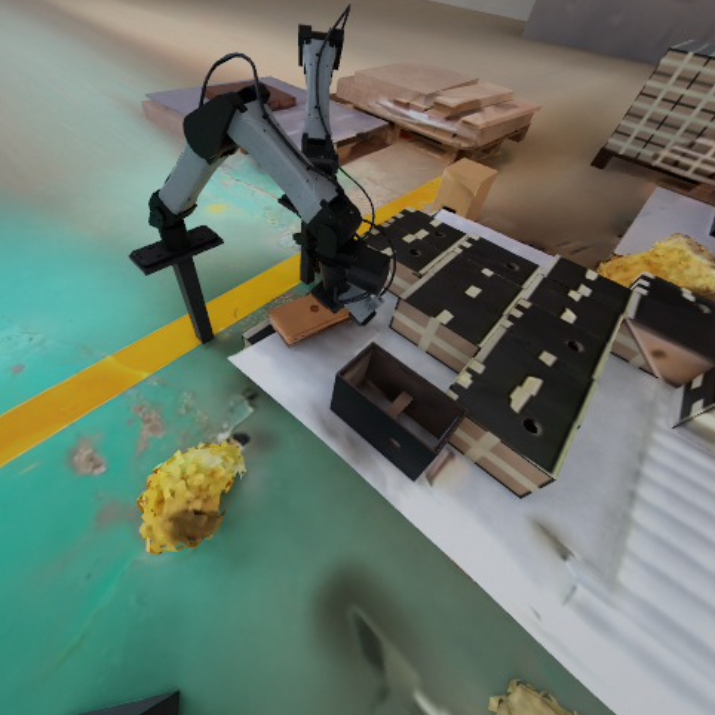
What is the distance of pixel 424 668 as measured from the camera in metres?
0.70

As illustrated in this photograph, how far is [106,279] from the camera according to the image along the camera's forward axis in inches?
45.50

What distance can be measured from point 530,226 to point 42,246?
2284 mm

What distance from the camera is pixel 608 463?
2.444 feet

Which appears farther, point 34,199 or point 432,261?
point 34,199

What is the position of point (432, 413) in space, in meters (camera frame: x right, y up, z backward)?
(0.138, -0.099, -0.662)

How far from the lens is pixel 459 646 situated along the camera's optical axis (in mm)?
734

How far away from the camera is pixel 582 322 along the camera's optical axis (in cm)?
83.0

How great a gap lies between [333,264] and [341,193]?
116 mm

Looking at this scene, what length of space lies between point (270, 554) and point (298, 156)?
0.80m

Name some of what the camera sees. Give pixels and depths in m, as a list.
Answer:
- taped box (422, 316): 0.784 m

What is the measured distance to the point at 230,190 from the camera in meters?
1.65

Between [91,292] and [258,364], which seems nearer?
[258,364]

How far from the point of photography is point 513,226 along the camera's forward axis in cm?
182.1

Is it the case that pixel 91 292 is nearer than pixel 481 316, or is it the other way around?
pixel 481 316

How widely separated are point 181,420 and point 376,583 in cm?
62.7

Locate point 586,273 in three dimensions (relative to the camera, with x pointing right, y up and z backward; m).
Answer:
(0.624, 0.242, -0.962)

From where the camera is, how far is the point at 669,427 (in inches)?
32.36
